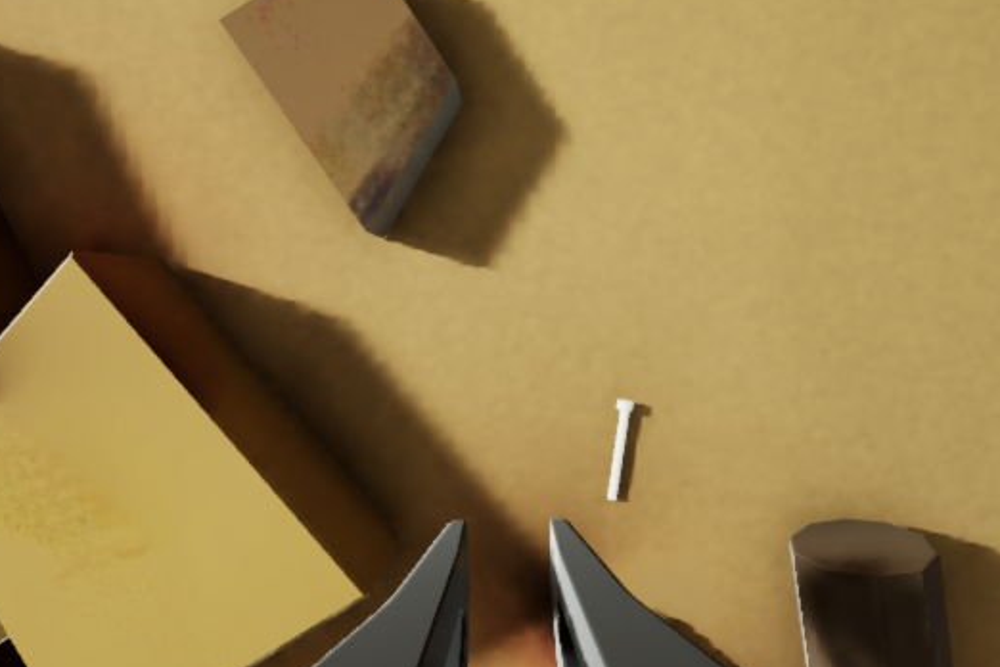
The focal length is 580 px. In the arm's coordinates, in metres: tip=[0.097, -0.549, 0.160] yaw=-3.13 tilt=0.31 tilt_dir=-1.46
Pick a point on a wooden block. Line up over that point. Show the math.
Wooden block: at (202, 483)
Spot straight below the gripper: (512, 450)
Error right in the image ≈ -0.079 m
Error up in the image ≈ 0.003 m
Image right, in the arm's axes = (cos(yaw), sin(yaw)) = (cos(-3.13), sin(-3.13)) = (-1.000, -0.012)
Image up, in the arm's axes = (-sin(yaw), cos(yaw)) = (0.012, -1.000)
Move = error right · image right + error up · image up = -0.079 · (-1.000, -0.012) + 0.003 · (0.012, -1.000) = (0.079, -0.002) m
Goal = tip + move = (0.097, -0.549) + (0.079, -0.002) = (0.176, -0.551) m
Length of the move = √(0.079² + (-0.002)²) = 0.079 m
Lined up before the move (within 0.02 m)? 0.079 ≥ 0.02, so no
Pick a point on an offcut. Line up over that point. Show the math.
Offcut: at (393, 100)
Spot straight below the gripper: (512, 450)
Error right in the image ≈ -0.029 m
Error up in the image ≈ 0.101 m
Image right, in the arm's axes = (cos(yaw), sin(yaw)) = (cos(-3.13), sin(-3.13)) = (-1.000, -0.012)
Image up, in the arm's axes = (-sin(yaw), cos(yaw)) = (0.012, -1.000)
Move = error right · image right + error up · image up = -0.029 · (-1.000, -0.012) + 0.101 · (0.012, -1.000) = (0.030, -0.101) m
Goal = tip + move = (0.097, -0.549) + (0.030, -0.101) = (0.127, -0.650) m
Length of the move = √(0.030² + (-0.101)²) = 0.105 m
Lined up before the move (within 0.02 m)? 0.105 ≥ 0.02, so no
